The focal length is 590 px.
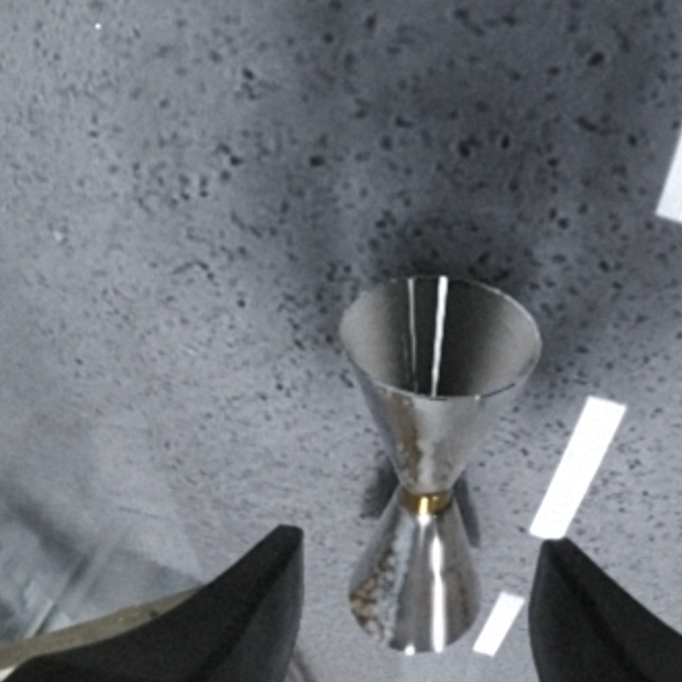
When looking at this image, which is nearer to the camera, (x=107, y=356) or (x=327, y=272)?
(x=327, y=272)

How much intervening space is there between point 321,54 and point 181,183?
5.5 centimetres

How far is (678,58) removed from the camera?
0.277ft

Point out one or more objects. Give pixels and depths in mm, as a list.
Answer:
- silver metal jigger (452, 360): 140 mm

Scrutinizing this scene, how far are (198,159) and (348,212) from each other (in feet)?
0.137

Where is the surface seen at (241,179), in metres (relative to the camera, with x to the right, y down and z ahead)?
(-0.025, -0.040, 0.141)

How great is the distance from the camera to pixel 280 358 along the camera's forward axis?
0.576 ft

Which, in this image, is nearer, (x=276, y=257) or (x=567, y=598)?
(x=567, y=598)

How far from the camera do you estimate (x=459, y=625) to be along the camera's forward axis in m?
0.169

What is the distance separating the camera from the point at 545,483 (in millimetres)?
165

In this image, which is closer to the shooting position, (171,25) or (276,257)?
(171,25)

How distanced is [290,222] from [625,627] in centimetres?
11.4

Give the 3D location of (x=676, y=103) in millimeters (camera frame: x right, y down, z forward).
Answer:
(60, -46, 89)

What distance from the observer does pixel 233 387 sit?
7.63 inches

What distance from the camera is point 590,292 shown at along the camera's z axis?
0.398 feet

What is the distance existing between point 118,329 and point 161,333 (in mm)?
21

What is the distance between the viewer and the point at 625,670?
5.9 cm

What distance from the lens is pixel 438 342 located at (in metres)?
0.139
